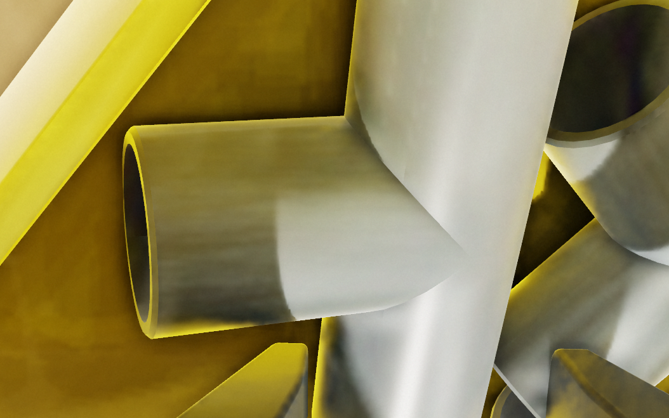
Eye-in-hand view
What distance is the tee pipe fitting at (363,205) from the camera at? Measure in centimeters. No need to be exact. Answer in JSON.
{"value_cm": 9}
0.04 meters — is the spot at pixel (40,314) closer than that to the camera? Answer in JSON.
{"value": false}
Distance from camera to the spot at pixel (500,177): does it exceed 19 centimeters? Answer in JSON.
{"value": false}
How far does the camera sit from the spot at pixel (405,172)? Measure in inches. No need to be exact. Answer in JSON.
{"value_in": 3}
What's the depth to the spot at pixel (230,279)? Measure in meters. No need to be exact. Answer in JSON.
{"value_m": 0.08}
